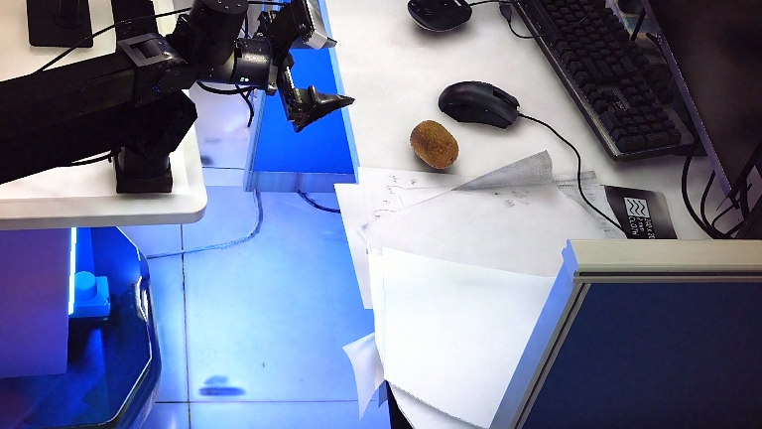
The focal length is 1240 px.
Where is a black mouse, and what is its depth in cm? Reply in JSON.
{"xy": [496, 106], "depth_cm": 175.5}
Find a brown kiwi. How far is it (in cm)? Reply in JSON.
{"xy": [446, 148], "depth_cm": 165.2}
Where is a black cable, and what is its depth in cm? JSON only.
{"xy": [504, 7], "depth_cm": 196.4}
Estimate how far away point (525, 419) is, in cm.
112.0
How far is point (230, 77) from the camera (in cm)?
147.7
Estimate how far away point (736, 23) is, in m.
1.563
